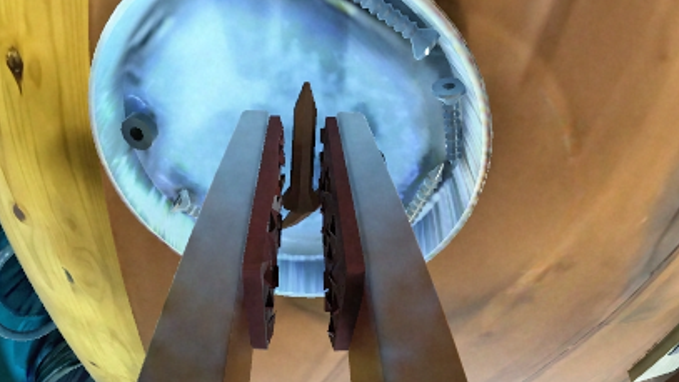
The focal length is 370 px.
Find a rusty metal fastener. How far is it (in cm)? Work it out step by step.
Location: (304, 124)
Endpoints: (301, 90), (301, 213)
Size in pixels = 213 − 90 = 123 px
Physical size ≈ 2.4 cm
Depth = focal length × physical size ÷ size in pixels = 370 × 2.4 ÷ 123 = 7.2 cm
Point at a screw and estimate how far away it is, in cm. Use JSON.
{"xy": [417, 35], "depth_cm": 6.5}
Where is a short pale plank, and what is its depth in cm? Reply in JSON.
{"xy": [664, 359], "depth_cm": 12.6}
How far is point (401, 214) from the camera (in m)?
0.043
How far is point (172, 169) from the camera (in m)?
0.104
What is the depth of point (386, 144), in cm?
8.8
